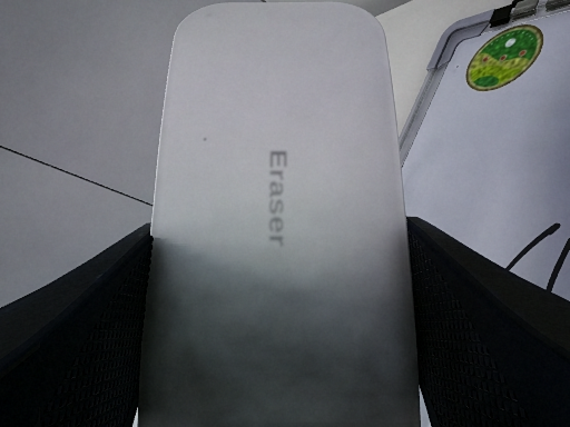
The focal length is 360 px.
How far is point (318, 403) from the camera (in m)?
0.074
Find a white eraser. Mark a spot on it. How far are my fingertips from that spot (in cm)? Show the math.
Where the fingertips would meet: at (281, 249), depth ≈ 9.6 cm
White eraser: at (269, 290), depth ≈ 7.7 cm
Ahead = object depth - fingertip depth = 7.7 - 9.6 = -1.9 cm
Right of the fingertips ≈ -0.2 cm
Down from the fingertips ≈ 0.7 cm
Distance = sqrt(ahead^2 + right^2 + down^2) = sqrt((-1.9)^2 + (-0.2)^2 + 0.7^2) = 2.0 cm
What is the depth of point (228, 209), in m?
0.081
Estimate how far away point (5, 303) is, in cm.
65.2
